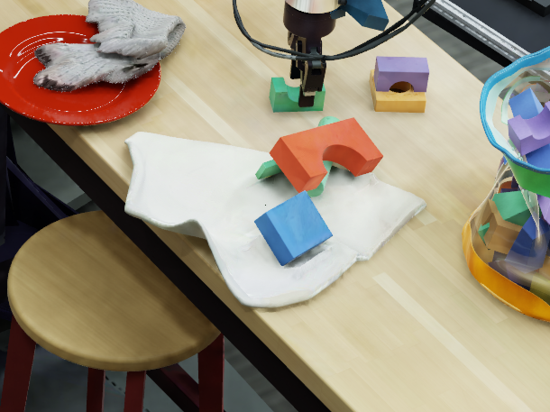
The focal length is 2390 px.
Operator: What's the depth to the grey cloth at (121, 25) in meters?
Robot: 3.49 metres
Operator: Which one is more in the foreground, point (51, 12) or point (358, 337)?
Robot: Point (358, 337)
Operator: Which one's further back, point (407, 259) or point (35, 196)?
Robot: Point (35, 196)
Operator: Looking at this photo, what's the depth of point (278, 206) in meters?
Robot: 3.19 metres
